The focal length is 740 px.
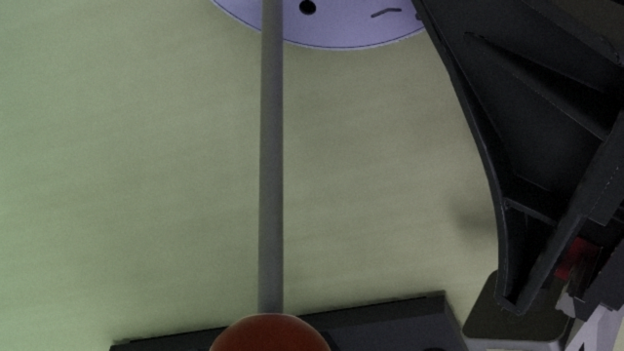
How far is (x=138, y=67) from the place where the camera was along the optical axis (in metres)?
0.301

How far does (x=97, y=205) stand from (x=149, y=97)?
3.20 inches

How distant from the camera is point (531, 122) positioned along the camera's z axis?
21.3 centimetres

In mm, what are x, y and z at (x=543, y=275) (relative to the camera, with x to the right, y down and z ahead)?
(69, 30, 220)

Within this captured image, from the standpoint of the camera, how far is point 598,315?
0.229 m

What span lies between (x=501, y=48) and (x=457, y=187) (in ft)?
0.424

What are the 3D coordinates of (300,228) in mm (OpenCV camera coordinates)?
(-5, 26, 359)

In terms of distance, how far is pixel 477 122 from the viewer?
8.48 inches

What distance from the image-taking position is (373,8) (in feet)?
0.741

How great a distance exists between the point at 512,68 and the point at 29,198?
0.854 ft

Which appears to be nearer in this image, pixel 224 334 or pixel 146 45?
pixel 224 334

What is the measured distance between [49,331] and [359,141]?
0.839 feet

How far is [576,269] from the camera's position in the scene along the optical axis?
9.24 inches

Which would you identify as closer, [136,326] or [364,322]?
[364,322]

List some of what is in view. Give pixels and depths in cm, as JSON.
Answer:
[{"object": "red black flathead screwdriver", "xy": [291, 328], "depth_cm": 13.6}]

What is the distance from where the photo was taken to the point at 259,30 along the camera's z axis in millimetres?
238

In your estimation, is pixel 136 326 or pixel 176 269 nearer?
pixel 176 269

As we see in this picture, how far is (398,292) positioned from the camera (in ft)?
1.265
